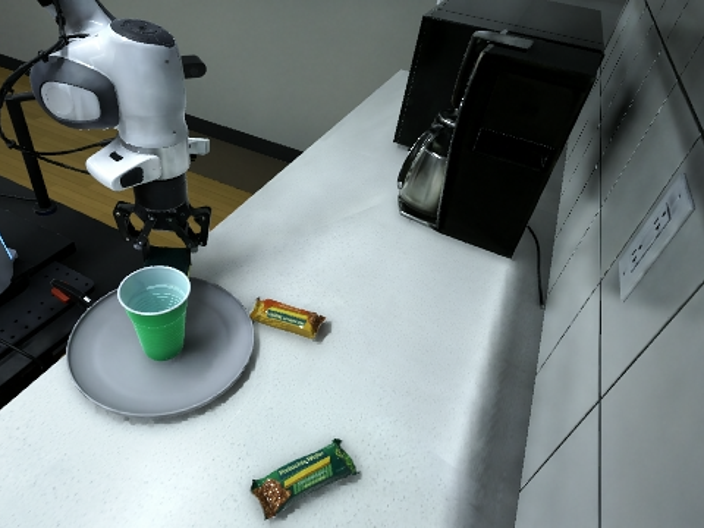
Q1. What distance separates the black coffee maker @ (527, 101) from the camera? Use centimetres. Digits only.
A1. 82

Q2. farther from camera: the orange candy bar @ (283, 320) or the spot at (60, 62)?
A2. orange candy bar @ (283, 320)

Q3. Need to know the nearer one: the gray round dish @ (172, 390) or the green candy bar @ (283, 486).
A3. green candy bar

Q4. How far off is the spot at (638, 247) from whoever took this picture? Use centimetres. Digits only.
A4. 53

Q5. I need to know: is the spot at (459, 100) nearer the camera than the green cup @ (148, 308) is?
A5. Nope

